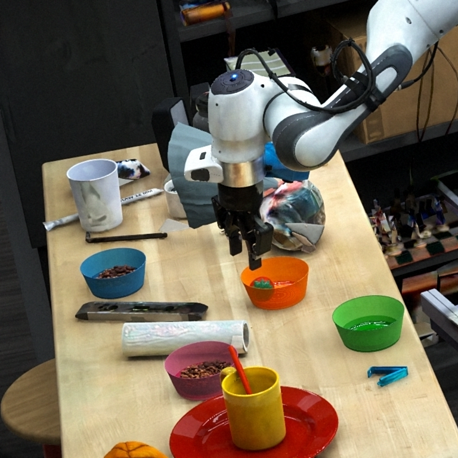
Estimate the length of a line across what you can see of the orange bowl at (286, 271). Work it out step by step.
Actual span ≈ 11.6 cm
Edge pixels: (242, 283), (307, 283)
Span in the image = 307 − 242 = 65 px
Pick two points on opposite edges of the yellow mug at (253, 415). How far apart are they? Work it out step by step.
Actual span ≈ 12.9 cm
Edge pixels: (247, 367), (259, 450)
Span in the image = √((259 − 247)² + (450 − 367)²) = 84 px
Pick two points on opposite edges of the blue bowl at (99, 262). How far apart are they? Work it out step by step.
Actual span ≈ 10.8 cm
Edge pixels: (85, 279), (144, 267)
Span in the image = √((144 − 85)² + (279 − 267)²) = 60 px
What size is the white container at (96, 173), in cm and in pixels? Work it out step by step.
Actual span ≈ 14.3 cm
Edge pixels: (90, 159), (98, 231)
Span in the image = √((98 − 90)² + (231 − 159)²) = 72 px
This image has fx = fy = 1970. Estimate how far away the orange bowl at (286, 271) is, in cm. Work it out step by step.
Distance from the camera = focal length × actual span ÷ span in the image = 1970 × 11.6 ÷ 65 = 351.6 cm
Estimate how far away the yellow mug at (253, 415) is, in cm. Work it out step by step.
Distance from the camera = focal length × actual span ÷ span in the image = 1970 × 12.9 ÷ 84 = 302.5 cm
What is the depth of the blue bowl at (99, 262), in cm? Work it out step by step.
Distance from the camera = focal length × actual span ÷ span in the image = 1970 × 10.8 ÷ 60 = 354.6 cm
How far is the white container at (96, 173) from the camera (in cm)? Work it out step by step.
Distance from the camera = focal length × actual span ÷ span in the image = 1970 × 14.3 ÷ 72 = 391.3 cm
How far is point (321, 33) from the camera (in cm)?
469.0
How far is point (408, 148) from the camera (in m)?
5.116
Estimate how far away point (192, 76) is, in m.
4.834
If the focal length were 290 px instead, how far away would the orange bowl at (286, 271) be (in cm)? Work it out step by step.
Distance from the camera = focal length × actual span ÷ span in the image = 290 × 11.6 ÷ 65 = 51.8 cm
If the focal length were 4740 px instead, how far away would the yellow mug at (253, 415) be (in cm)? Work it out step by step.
Distance from the camera = focal length × actual span ÷ span in the image = 4740 × 12.9 ÷ 84 = 727.9 cm
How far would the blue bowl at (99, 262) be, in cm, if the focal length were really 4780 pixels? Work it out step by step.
Distance from the camera = focal length × actual span ÷ span in the image = 4780 × 10.8 ÷ 60 = 860.4 cm
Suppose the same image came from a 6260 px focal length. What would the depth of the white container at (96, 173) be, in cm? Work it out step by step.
Distance from the camera = focal length × actual span ÷ span in the image = 6260 × 14.3 ÷ 72 = 1243.3 cm
